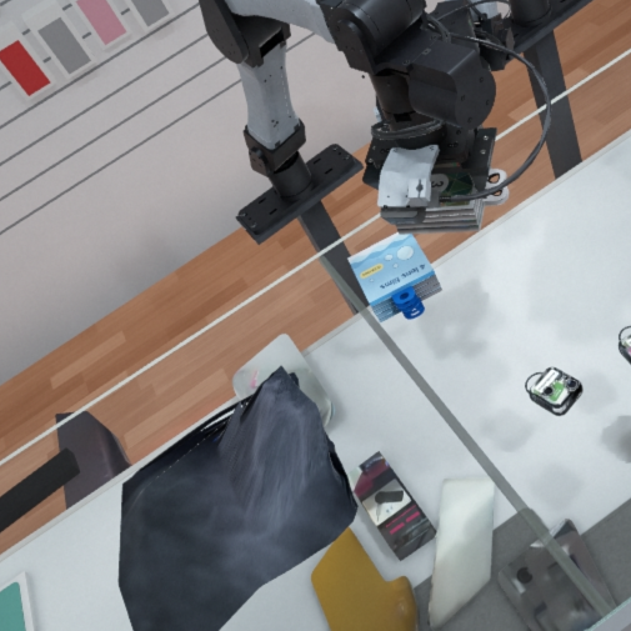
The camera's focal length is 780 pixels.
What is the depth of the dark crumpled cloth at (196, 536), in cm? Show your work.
Real size ≈ 29.5 cm
Opposite edges: (121, 592), (329, 439)
Size in the image = sqrt((329 - 121)^2 + (592 - 439)^2) = 258 px
Distance = focal length * real size / size in the image = 780 * 29.5 / 258 = 89.2 cm
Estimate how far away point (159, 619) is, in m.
0.82
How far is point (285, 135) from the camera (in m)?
1.11
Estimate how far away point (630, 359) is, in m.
0.83
